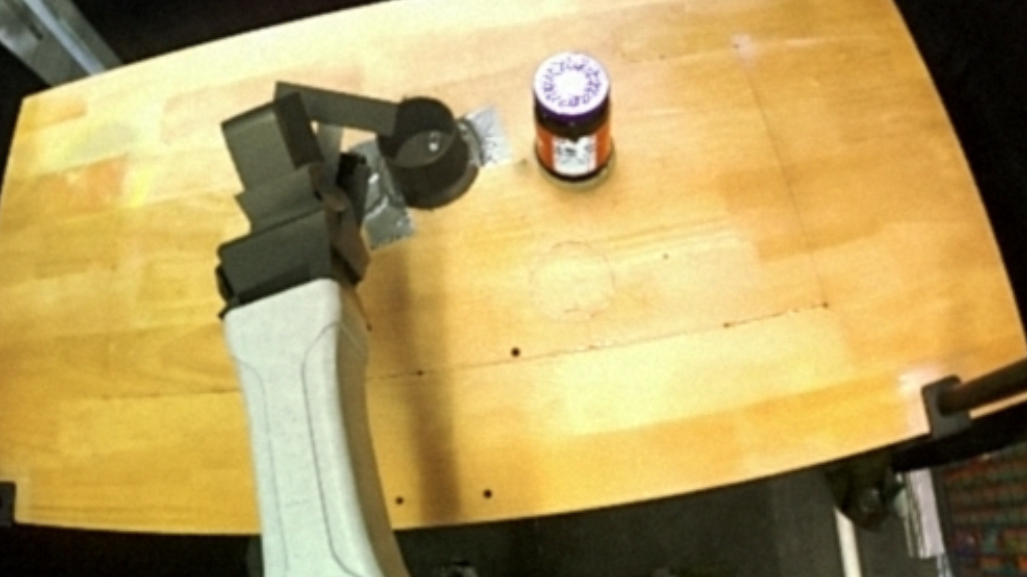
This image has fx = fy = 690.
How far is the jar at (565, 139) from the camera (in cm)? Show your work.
True span ≈ 6.6 cm
Opposite edges: (537, 141), (610, 137)
Span in the image = sqrt((610 - 537)^2 + (141 - 137)^2) = 73 px
Distance = focal length * true span / span in the image = 690 * 6.6 / 73 = 62.4 cm
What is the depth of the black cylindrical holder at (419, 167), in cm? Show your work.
True span ≈ 7.5 cm
Opposite edges: (389, 170), (460, 135)
Span in the image = sqrt((460 - 389)^2 + (170 - 135)^2) = 79 px
Distance = focal length * true span / span in the image = 690 * 7.5 / 79 = 65.5 cm
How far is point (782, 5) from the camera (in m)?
0.74
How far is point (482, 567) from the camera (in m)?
1.30
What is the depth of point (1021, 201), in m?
0.67
